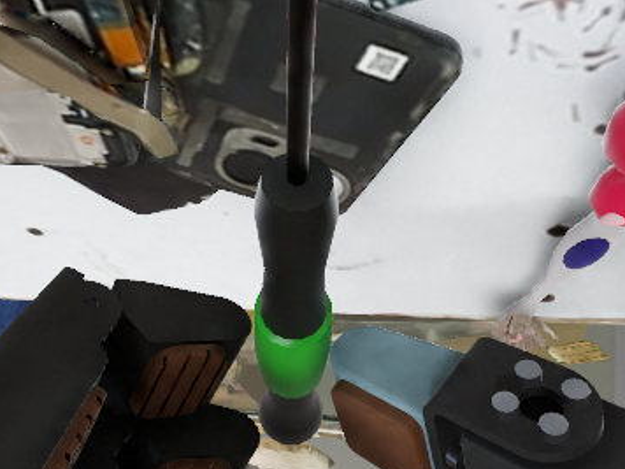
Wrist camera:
[request] How far does the camera sit from the black green screwdriver at pixel (x=308, y=238)?
[reply] 7.9 centimetres.
[request] How far does the camera sit from pixel (x=262, y=464)?
[reply] 80.4 centimetres.
[request] How far does the camera sit from pixel (x=165, y=297)?
[reply] 11.8 centimetres.
[request] How far does the camera sit from pixel (x=165, y=116)?
[reply] 16.4 centimetres.
[request] How far does the camera sit from pixel (x=438, y=250)?
[reply] 22.1 centimetres.
[request] How far does the camera sit from pixel (x=381, y=355)?
[reply] 11.9 centimetres.
[request] pixel (x=320, y=222) further from lens than pixel (x=292, y=455)
(Y/N)
[reply] N.
[request] Judging from the image, how far is the black green screwdriver at pixel (x=308, y=238) from pixel (x=320, y=222)?
[reply] 0.3 centimetres.
